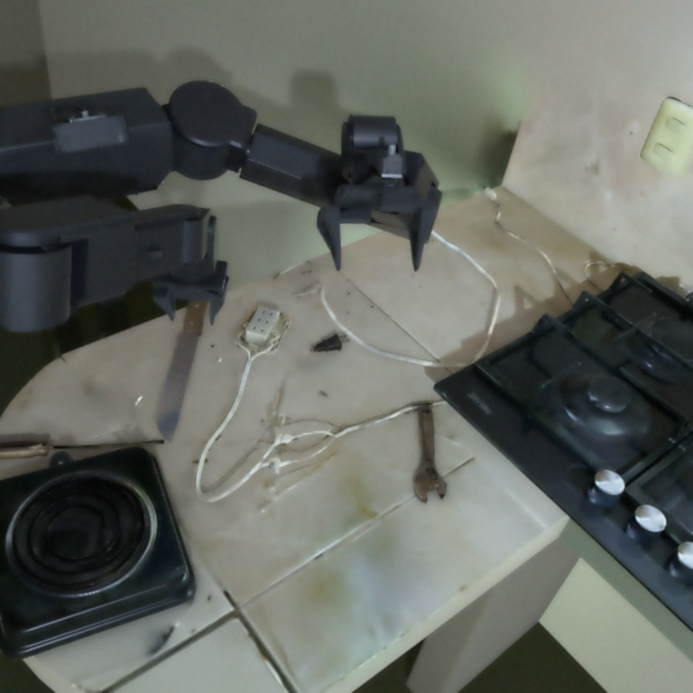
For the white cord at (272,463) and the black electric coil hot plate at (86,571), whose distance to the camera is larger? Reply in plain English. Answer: From the camera's viewpoint, the farther of the white cord at (272,463) and the black electric coil hot plate at (86,571) is the white cord.
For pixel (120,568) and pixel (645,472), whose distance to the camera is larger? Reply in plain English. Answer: From the camera's viewpoint, the farther of pixel (120,568) and pixel (645,472) is pixel (645,472).
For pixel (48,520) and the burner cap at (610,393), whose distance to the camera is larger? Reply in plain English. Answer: From the camera's viewpoint, the farther of pixel (48,520) and the burner cap at (610,393) is the burner cap at (610,393).
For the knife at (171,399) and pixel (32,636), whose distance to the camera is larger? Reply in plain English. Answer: From the camera's viewpoint, the farther of the knife at (171,399) and pixel (32,636) is the knife at (171,399).
